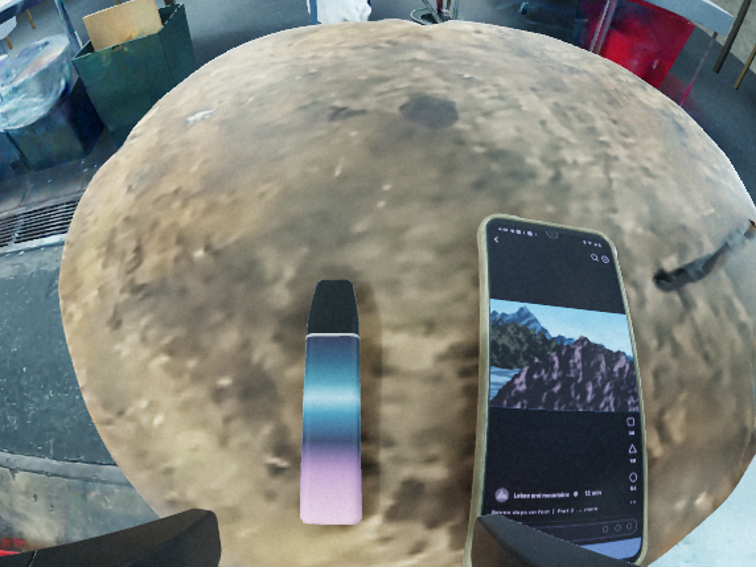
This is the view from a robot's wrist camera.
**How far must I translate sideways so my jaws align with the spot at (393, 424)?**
Should be 0.6 inches to the right.

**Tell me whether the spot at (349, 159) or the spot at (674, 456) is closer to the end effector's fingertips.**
I'd say the spot at (674, 456).

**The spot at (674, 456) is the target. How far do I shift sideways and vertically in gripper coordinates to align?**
The in-plane displacement from the gripper axis to the spot at (674, 456) amounts to 5.6 inches to the right and 1.1 inches down.

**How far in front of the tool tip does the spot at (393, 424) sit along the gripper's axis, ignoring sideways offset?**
Roughly 3.3 inches ahead of the tips.

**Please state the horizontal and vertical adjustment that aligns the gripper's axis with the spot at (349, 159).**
Move the gripper 0.2 inches to the left and 5.1 inches up.

